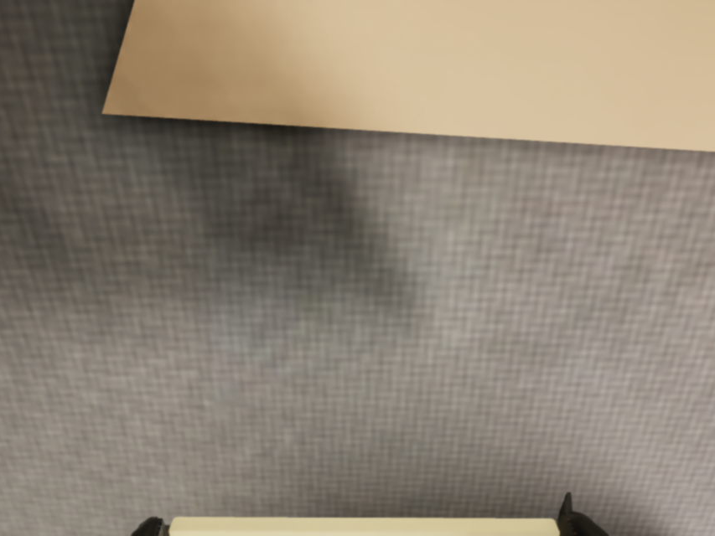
<question>What depth would a depth sensor at the camera report for the point at x=326, y=44?</question>
<answer>9.2 centimeters from the camera.</answer>
<question>What depth would a depth sensor at the camera report for the point at x=552, y=7?</question>
<answer>9.1 centimeters from the camera.</answer>
<question>What depth would a depth sensor at the camera report for the point at x=608, y=78?</question>
<answer>9.6 centimeters from the camera.</answer>
<question>What depth would a depth sensor at the camera report for the point at x=519, y=50?</question>
<answer>9.3 centimeters from the camera.</answer>
